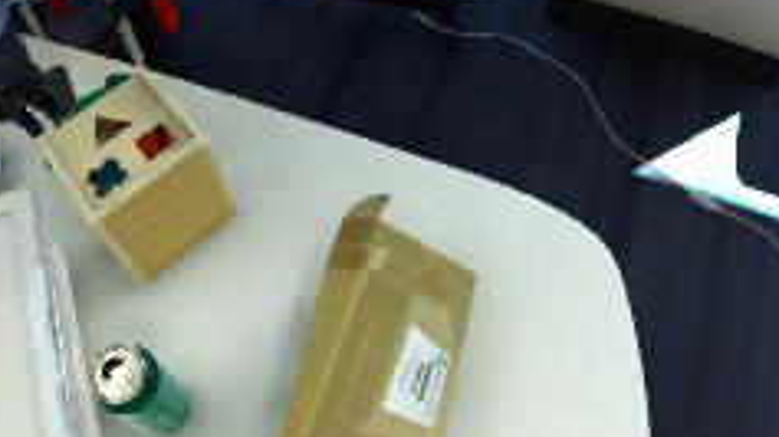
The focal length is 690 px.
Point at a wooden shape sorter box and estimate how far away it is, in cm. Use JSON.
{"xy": [123, 221], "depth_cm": 62.8}
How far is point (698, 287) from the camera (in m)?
1.461
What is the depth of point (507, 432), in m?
0.622
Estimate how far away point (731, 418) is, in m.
1.305
